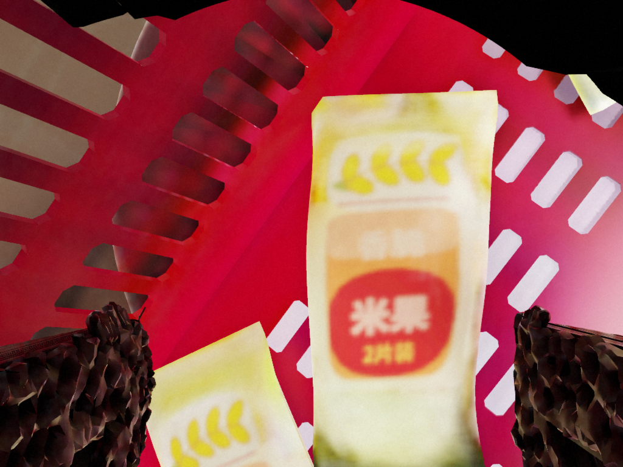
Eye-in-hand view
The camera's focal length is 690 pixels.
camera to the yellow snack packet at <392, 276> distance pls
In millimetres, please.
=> Depth: 162 millimetres.
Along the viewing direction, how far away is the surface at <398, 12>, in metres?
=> 0.186 metres or so.
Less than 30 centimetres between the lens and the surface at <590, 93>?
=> Yep
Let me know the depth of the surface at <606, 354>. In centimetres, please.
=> That's 7.4 centimetres.
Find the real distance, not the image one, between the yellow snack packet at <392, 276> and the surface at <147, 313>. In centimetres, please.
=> The distance is about 6.8 centimetres.
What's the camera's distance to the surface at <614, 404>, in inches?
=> Depth: 2.8 inches.
